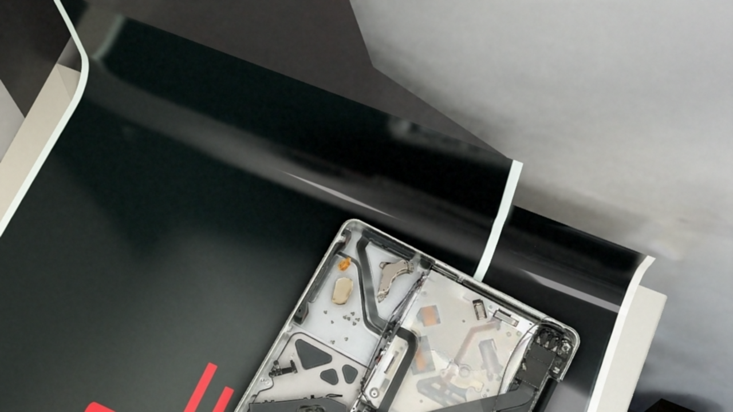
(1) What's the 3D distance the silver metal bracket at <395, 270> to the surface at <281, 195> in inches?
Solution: 5.0
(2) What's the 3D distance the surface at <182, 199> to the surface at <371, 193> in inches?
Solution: 6.7
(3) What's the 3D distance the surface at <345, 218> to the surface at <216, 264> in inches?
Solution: 4.7
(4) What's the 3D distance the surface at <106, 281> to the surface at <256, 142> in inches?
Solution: 7.1
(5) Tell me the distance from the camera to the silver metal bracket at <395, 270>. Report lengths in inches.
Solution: 39.1
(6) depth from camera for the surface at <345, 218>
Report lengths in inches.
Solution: 40.2
